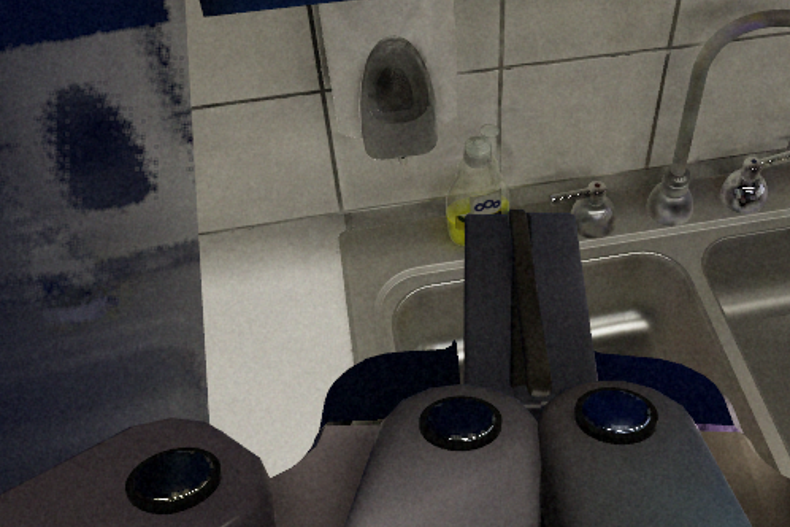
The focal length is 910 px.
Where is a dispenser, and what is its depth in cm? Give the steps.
Location: (391, 119)
Edges: (360, 100), (435, 100)
Size in pixels = 435 − 360 = 75 px
Real size ≈ 7.5 cm
Depth = focal length × real size ÷ size in pixels = 910 × 7.5 ÷ 75 = 91.0 cm
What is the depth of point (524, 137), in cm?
112.2
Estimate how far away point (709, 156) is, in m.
1.215
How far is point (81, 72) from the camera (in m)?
0.227
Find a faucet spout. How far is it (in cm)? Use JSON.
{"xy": [755, 23], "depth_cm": 91.3}
